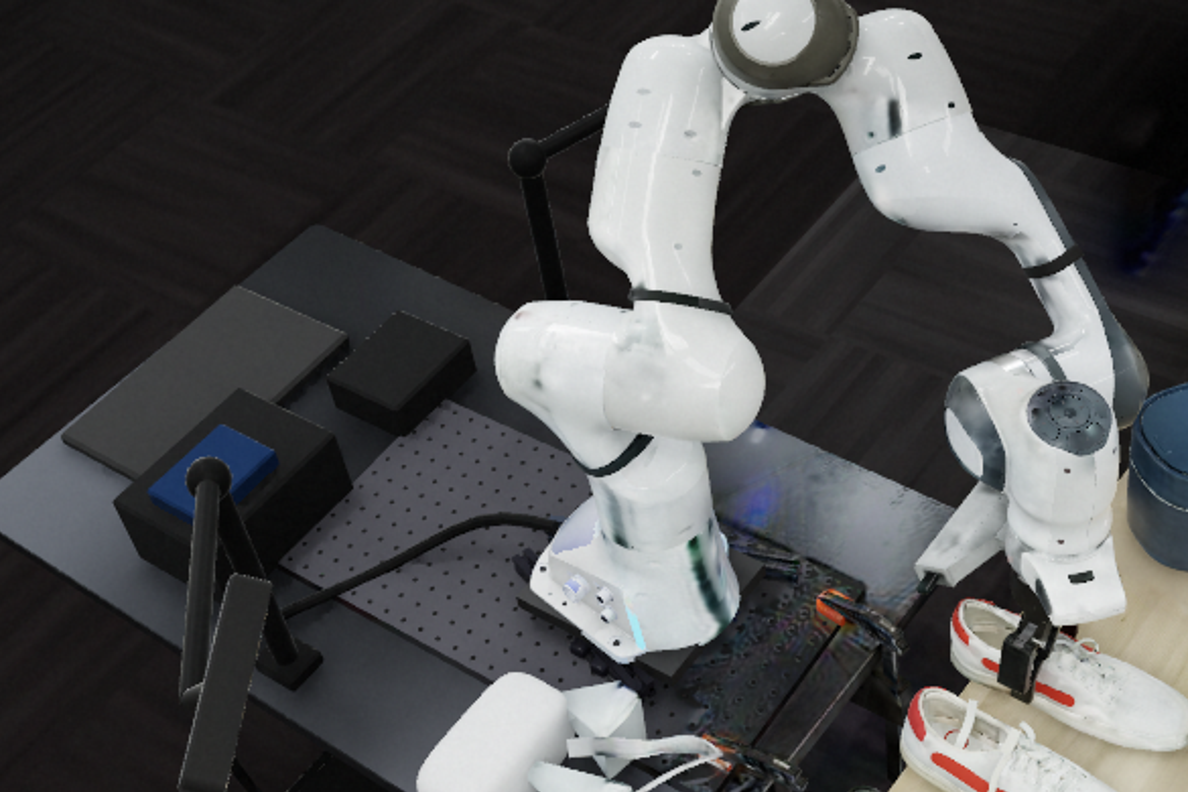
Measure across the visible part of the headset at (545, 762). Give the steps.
Physical size ~ 23.4 cm
Edge pixels: (432, 750), (672, 776)
Size in pixels = sqrt((672 - 432)**2 + (776 - 750)**2) = 241 px
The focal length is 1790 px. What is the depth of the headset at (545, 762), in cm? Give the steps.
Distance from the camera = focal length * physical size / size in pixels = 1790 * 23.4 / 241 = 173.8 cm
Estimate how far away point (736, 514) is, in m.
1.992
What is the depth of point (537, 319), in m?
1.619
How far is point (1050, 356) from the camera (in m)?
1.559
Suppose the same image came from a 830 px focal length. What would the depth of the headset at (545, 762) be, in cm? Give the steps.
Distance from the camera = focal length * physical size / size in pixels = 830 * 23.4 / 241 = 80.6 cm
